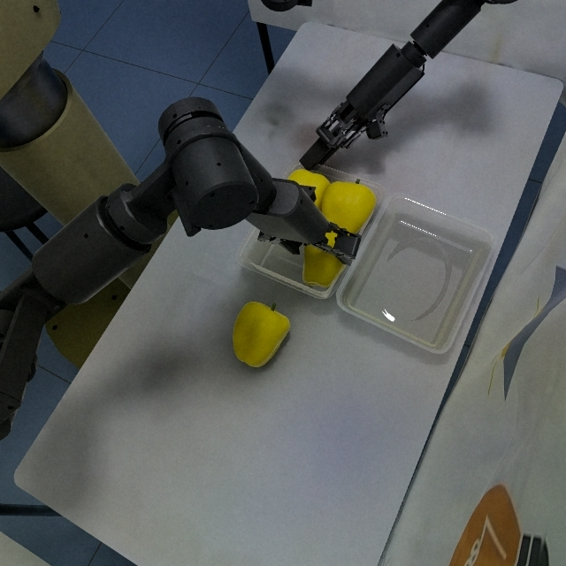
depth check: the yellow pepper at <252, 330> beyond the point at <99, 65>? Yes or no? no
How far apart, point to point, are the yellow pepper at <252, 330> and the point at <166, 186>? 30.3 centimetres
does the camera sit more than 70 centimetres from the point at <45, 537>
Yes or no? yes
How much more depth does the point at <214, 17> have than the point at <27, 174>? 143.7 centimetres
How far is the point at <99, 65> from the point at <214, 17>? 52.4 centimetres
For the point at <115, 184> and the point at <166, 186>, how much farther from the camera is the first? 41.0 centimetres
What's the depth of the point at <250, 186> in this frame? 40.9 centimetres
